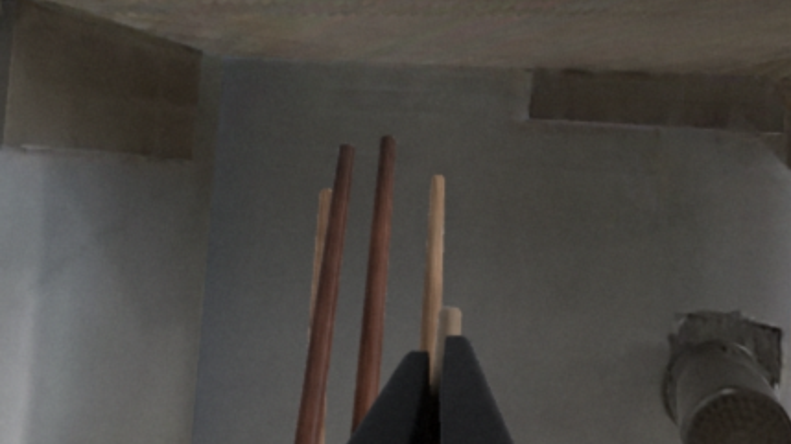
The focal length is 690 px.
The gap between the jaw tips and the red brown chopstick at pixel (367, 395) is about 3.0 inches.
